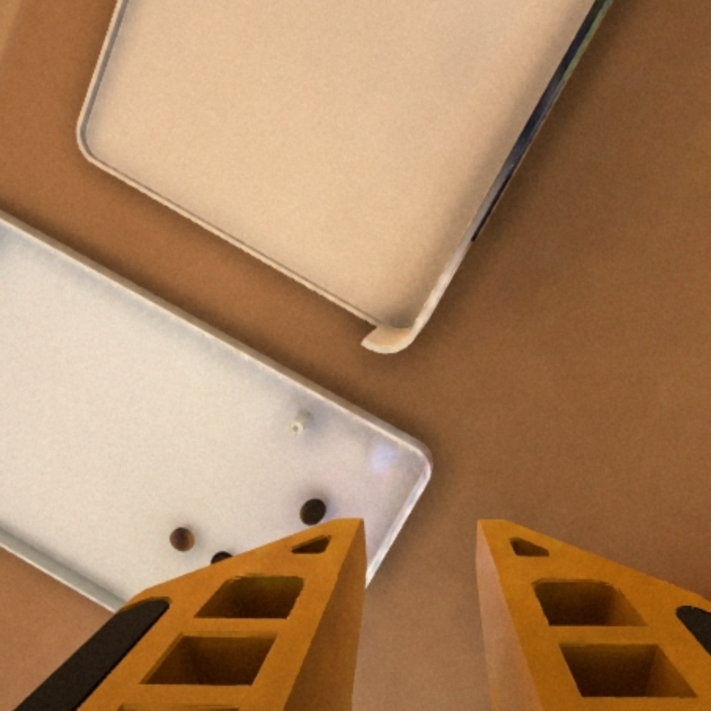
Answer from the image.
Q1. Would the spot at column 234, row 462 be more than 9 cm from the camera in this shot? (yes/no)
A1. yes

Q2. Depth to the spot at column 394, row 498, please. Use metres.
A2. That's 0.163 m.

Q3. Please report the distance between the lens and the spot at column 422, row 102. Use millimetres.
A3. Depth: 134 mm.

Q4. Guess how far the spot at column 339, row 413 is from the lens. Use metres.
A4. 0.161 m.

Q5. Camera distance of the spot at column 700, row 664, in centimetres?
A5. Maybe 5.1 cm.

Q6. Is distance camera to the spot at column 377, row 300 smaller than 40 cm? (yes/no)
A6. yes

